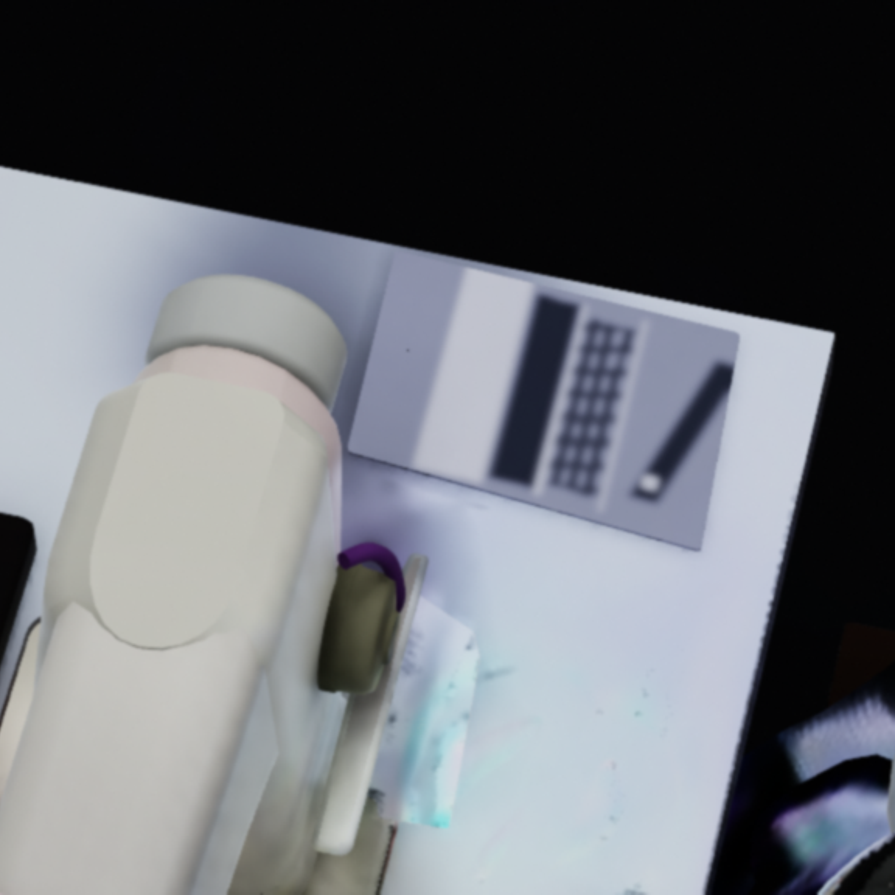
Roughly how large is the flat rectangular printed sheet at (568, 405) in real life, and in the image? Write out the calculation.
Real size ≈ 16.6 cm
Opposite edges: (368, 357), (720, 442)
Apparent size = √((720 − 368)² + (442 − 357)²) = 362 px
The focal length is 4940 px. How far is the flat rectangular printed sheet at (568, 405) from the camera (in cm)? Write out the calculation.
Depth = focal length × real size ÷ apparent size = 4940 × 16.6 ÷ 362 = 226.5 cm
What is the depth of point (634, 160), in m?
3.204
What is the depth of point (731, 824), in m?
2.271
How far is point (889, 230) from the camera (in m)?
3.172
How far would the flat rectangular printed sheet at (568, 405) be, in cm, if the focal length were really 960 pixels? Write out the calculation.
Depth = focal length × real size ÷ apparent size = 960 × 16.6 ÷ 362 = 44.0 cm
